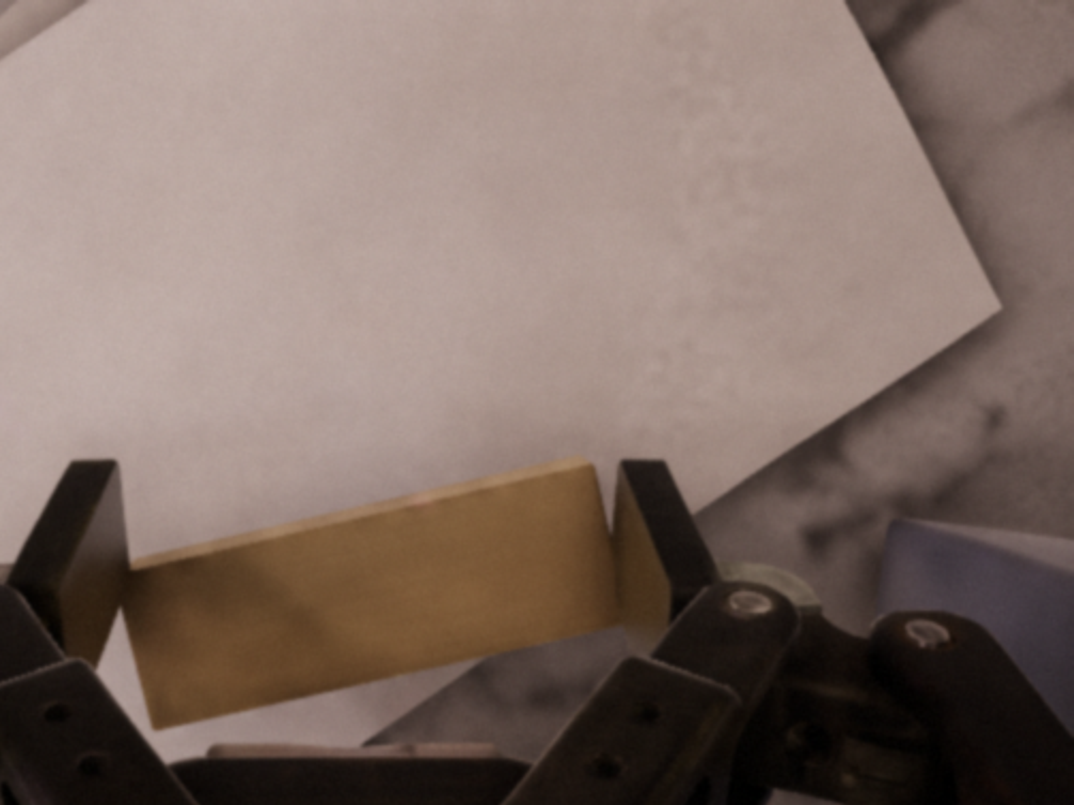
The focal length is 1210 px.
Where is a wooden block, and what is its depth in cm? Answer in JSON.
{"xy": [457, 564], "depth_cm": 18.3}
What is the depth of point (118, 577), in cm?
18.0
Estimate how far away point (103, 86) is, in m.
0.239
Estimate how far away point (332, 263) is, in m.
0.234
